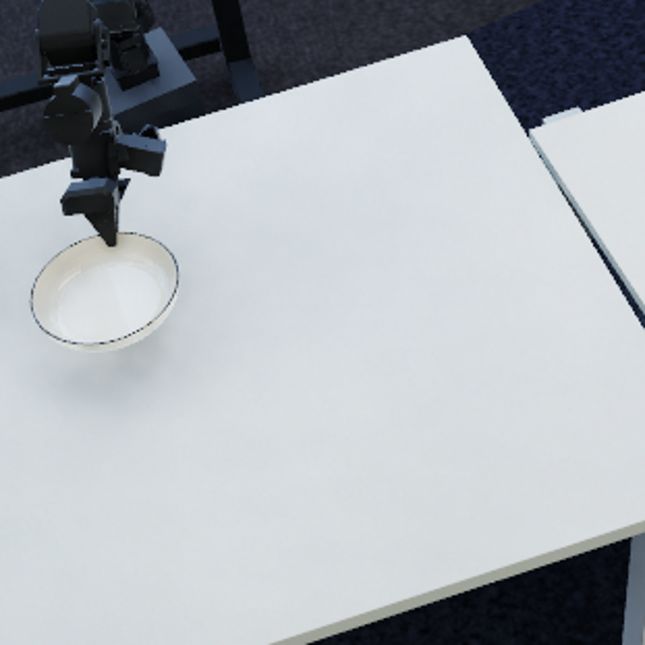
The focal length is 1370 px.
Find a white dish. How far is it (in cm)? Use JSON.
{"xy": [106, 301], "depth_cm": 163.1}
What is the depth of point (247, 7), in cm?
321.5
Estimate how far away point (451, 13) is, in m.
3.086
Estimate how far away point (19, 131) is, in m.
3.064
